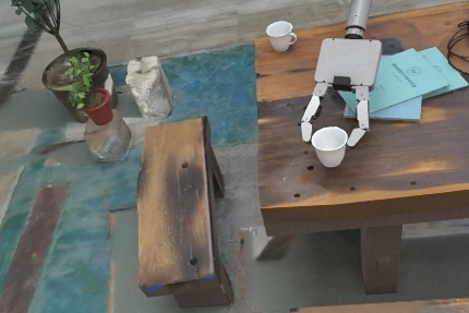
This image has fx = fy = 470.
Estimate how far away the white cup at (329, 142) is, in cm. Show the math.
True size ≈ 10.4 cm
Edges: (329, 127), (329, 166)
Apparent size = 166 − 127 = 39 px
Distance from the camera = focal length × true size / apparent size = 470 × 10.4 / 39 = 125.3 cm
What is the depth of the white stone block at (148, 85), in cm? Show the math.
True size ≈ 34.4 cm
Edges: (137, 57), (160, 115)
Apparent size = √((160 − 137)² + (115 − 57)²) = 62 px
Distance from the camera = focal length × true size / apparent size = 470 × 34.4 / 62 = 260.8 cm
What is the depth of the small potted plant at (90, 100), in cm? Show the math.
True size ≈ 33.9 cm
Edges: (70, 66), (104, 124)
Apparent size = √((104 − 70)² + (124 − 66)²) = 67 px
Distance from the camera = focal length × true size / apparent size = 470 × 33.9 / 67 = 237.8 cm
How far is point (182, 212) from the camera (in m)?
1.73
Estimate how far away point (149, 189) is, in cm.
183.7
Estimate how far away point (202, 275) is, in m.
1.54
